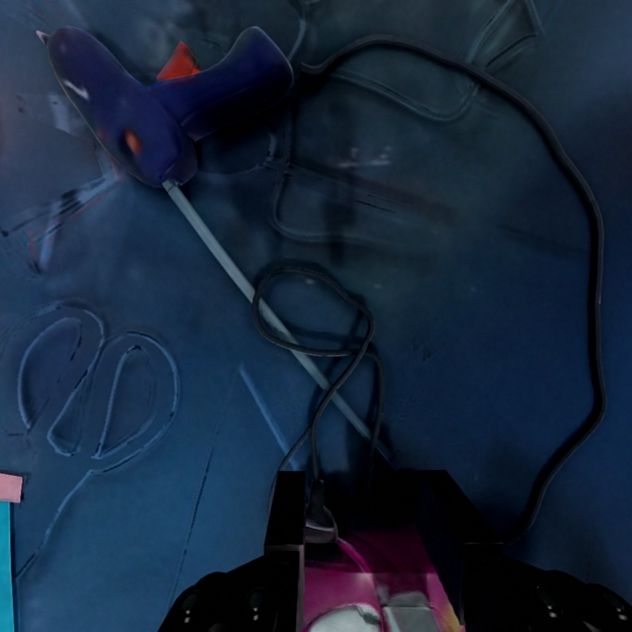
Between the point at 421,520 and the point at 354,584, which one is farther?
the point at 354,584

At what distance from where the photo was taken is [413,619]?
12.0 cm

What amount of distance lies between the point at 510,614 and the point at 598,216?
227 millimetres

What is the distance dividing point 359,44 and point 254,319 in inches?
7.52

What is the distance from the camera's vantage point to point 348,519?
0.511ft

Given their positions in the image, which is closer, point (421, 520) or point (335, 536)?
point (421, 520)

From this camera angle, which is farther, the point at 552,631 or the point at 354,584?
the point at 354,584

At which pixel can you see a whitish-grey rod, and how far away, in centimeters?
(220, 251), 14.1 centimeters

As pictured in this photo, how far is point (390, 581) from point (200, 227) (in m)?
0.23

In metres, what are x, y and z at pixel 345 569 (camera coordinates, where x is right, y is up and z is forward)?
(0.015, -0.142, 0.130)

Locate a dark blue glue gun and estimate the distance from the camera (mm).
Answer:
(196,105), 127 mm

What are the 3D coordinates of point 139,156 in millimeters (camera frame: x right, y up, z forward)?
(-107, 96, 132)

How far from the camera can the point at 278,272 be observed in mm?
147

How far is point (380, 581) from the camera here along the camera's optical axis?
12.9 cm

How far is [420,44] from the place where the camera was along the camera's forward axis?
0.15m

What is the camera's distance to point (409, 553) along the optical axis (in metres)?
0.14

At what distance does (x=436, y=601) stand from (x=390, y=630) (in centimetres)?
3.5

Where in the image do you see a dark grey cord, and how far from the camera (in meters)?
[505,91], 0.151 meters

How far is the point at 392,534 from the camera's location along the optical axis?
0.15m

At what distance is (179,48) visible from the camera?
0.13 m
